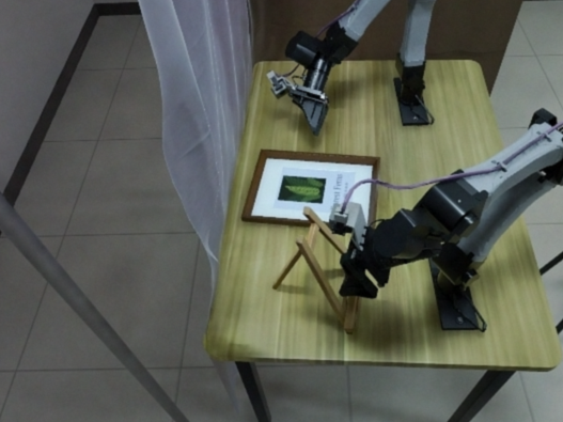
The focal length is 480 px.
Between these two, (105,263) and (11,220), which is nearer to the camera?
(11,220)

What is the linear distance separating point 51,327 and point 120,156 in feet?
2.993

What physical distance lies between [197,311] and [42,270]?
1.377m

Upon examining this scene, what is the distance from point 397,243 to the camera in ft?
2.235

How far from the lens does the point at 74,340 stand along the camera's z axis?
72.08 inches

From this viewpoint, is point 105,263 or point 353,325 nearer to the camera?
point 353,325

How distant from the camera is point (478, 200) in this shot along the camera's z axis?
0.701m

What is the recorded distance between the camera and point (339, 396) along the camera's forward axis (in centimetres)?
162.7

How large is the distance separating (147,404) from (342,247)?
106.6 centimetres

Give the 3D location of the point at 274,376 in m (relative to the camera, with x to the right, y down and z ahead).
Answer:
(-0.025, 0.586, 1.688)

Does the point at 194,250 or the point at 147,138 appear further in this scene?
the point at 147,138

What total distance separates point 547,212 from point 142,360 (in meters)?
1.774

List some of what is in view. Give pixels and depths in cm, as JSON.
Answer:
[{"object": "light wooden easel", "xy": [349, 307], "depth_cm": 97.5}]

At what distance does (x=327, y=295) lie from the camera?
91.8cm

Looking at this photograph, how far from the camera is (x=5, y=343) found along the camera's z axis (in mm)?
1843

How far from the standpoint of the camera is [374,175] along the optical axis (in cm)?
122.6

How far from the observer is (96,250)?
2082 mm

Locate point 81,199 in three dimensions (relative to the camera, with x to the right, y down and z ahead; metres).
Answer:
(-0.923, -0.054, 2.270)
